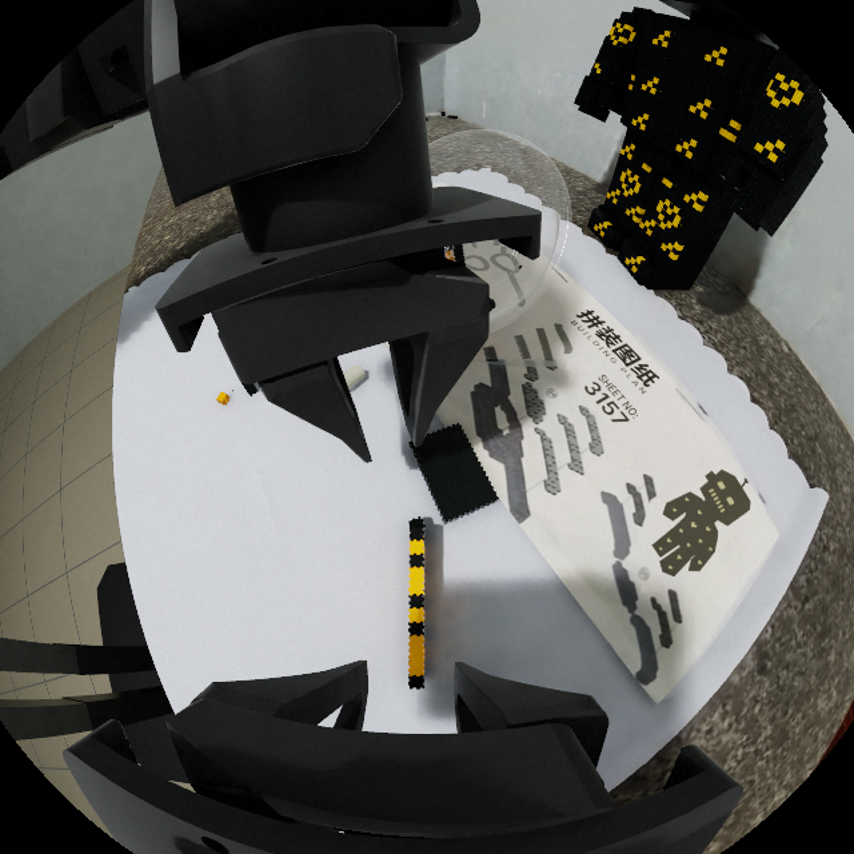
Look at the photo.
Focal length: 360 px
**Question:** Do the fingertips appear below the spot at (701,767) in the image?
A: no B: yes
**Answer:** A

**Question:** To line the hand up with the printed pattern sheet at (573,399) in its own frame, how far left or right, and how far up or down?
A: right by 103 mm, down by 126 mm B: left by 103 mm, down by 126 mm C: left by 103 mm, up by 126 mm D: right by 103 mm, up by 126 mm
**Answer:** D

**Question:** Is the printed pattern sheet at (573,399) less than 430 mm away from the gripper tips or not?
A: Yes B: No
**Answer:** A

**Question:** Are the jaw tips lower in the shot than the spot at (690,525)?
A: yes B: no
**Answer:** A

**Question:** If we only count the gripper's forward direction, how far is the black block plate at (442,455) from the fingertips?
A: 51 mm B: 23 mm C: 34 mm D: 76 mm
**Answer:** D

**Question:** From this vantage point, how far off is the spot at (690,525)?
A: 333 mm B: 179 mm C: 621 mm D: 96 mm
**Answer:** B

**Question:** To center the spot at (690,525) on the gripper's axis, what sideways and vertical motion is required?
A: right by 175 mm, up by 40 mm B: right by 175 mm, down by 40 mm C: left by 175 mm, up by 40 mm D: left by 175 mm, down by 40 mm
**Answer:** A

